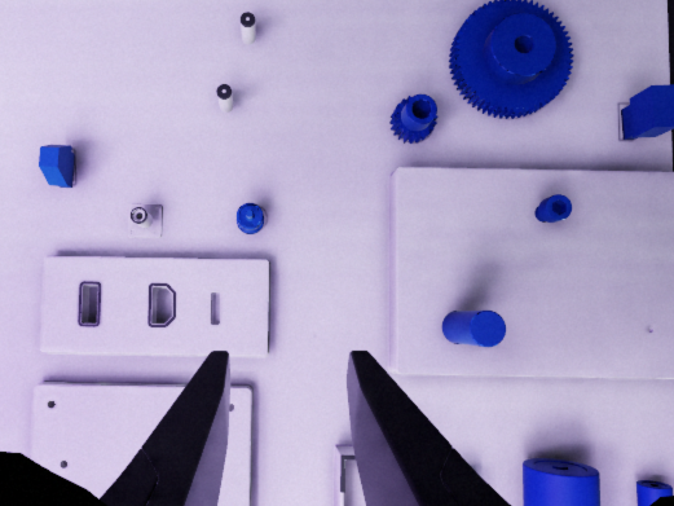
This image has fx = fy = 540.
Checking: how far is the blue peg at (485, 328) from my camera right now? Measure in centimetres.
24.4
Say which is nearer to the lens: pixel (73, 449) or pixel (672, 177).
pixel (73, 449)
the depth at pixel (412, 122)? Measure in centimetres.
28.3
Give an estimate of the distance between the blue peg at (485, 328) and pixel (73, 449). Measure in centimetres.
20.6
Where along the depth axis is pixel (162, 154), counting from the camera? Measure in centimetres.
28.2
